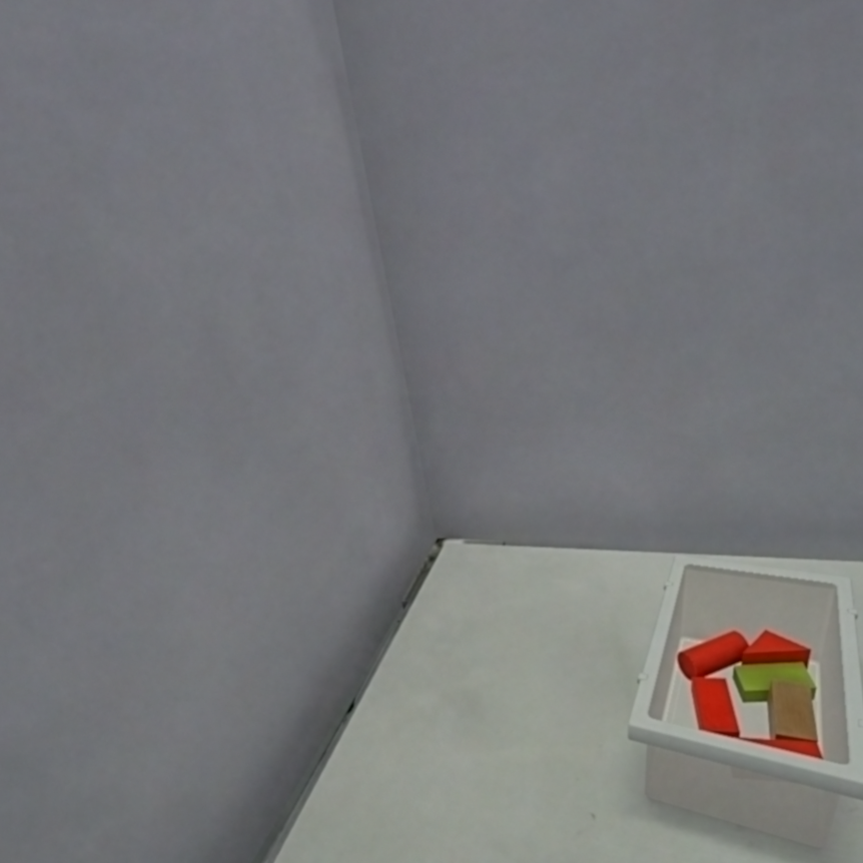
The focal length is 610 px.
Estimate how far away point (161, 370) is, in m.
0.369
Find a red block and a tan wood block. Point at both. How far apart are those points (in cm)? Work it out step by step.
Red block: pixel (700, 658), depth: about 46.6 cm
Tan wood block: pixel (791, 725), depth: about 40.2 cm
Offset in the image plane: about 4.6 cm
Depth offset = 46.6 - 40.2 = 6.4 cm
Straight-line distance = sqrt(offset in the image plane^2 + depth offset^2) = sqrt(4.6^2 + 6.4^2) = 7.9 cm
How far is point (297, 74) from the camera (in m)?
0.485
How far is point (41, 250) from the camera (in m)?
0.297
